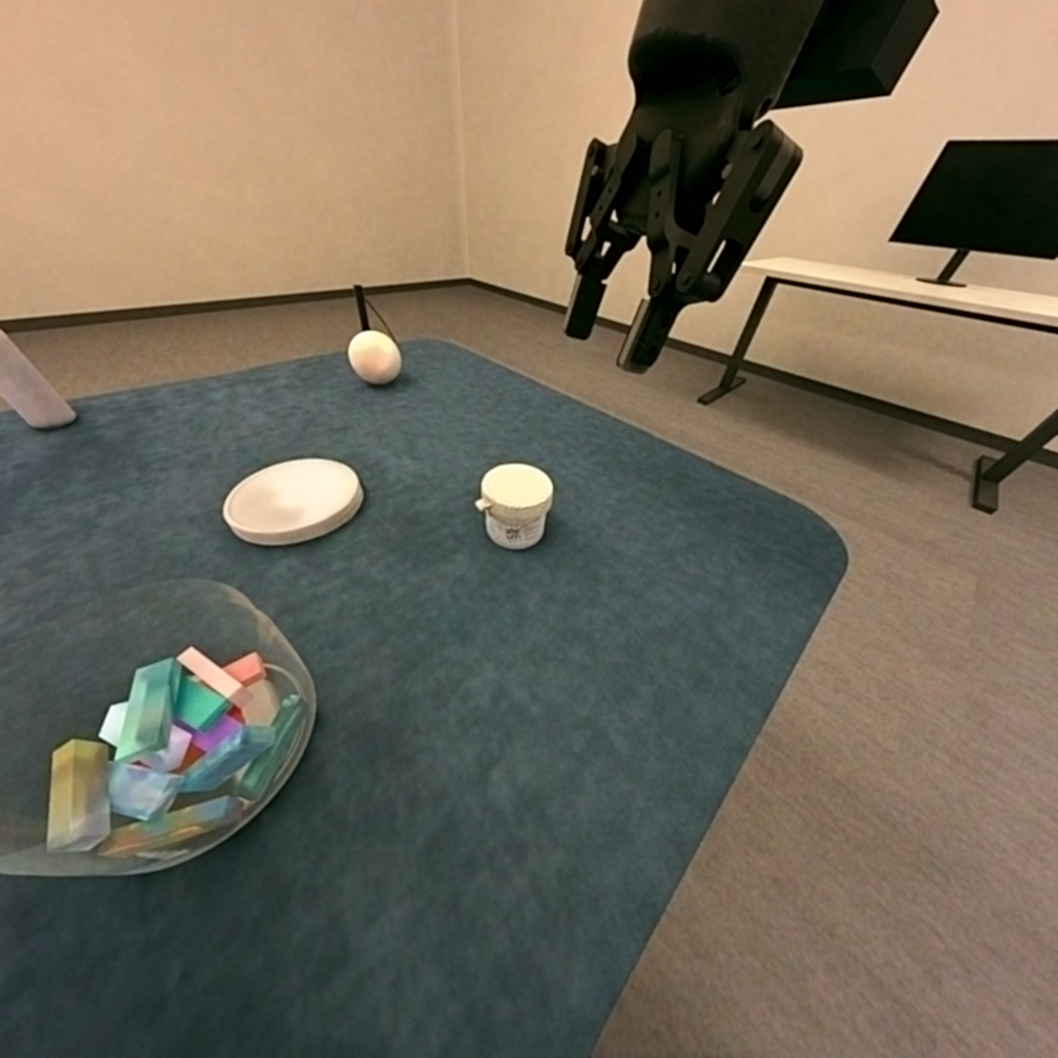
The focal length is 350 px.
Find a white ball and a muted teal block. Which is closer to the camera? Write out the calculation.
White ball: at (378, 359), depth ≈ 45.7 cm
Muted teal block: at (154, 700), depth ≈ 16.2 cm
Comparison: 16.2 < 45.7
Closer to the camera: muted teal block
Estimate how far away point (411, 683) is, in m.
0.207
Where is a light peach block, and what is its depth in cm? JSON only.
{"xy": [202, 671], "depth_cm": 18.0}
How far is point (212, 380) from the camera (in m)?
0.476
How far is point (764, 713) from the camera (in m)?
0.208
